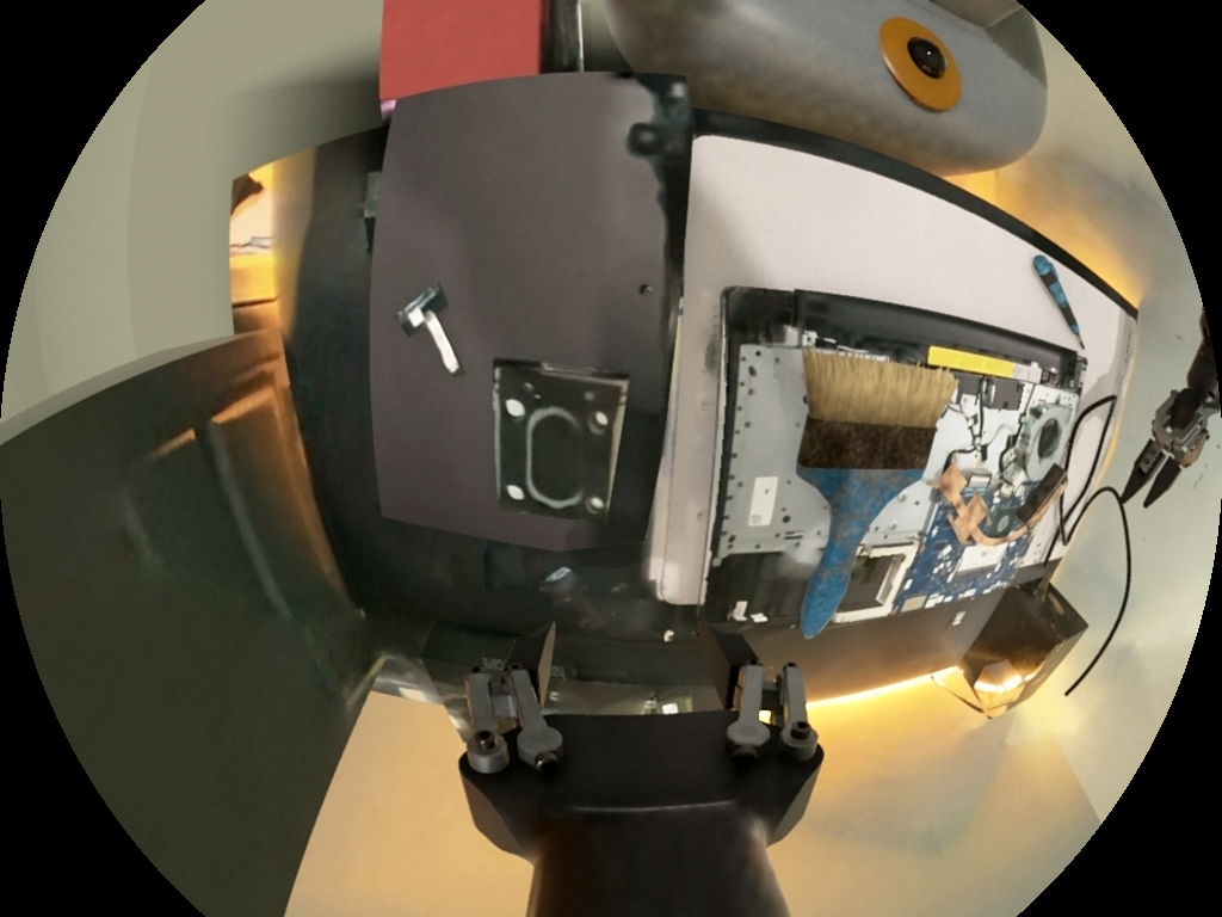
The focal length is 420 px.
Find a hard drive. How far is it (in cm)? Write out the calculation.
Position in the image: (534, 407)
Endpoints: (494, 432), (617, 447)
Size in pixels = sqrt((617 - 494)^2 + (447 - 432)^2) = 124 px
True size ≈ 6.9 cm
Distance from the camera = focal length * true size / size in pixels = 420 * 6.9 / 124 = 23.4 cm
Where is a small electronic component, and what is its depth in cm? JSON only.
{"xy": [437, 300], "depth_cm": 19.7}
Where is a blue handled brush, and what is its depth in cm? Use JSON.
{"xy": [856, 450], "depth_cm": 22.2}
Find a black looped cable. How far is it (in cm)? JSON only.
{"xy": [1082, 414], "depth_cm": 22.0}
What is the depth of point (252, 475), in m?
0.188
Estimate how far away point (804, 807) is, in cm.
7.6
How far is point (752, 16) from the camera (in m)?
0.180
